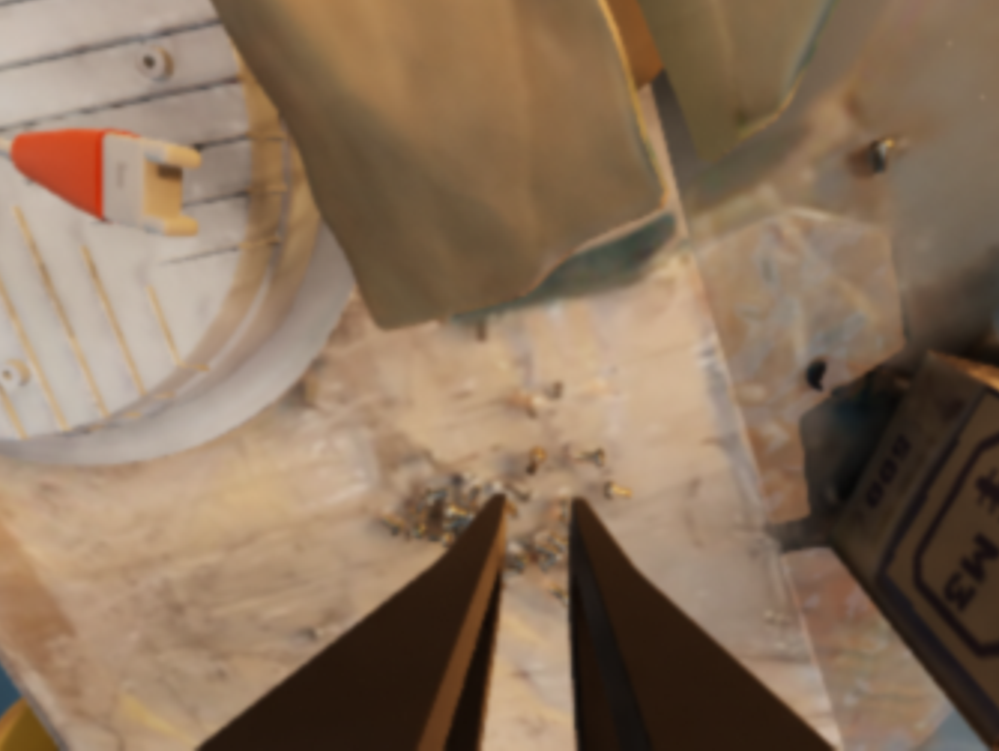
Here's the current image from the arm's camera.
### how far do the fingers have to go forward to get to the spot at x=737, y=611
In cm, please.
2.8

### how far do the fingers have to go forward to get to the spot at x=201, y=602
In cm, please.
2.4

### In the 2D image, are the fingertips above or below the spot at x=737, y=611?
above

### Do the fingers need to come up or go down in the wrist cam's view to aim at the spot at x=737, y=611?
down

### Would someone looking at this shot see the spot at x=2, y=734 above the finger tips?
no

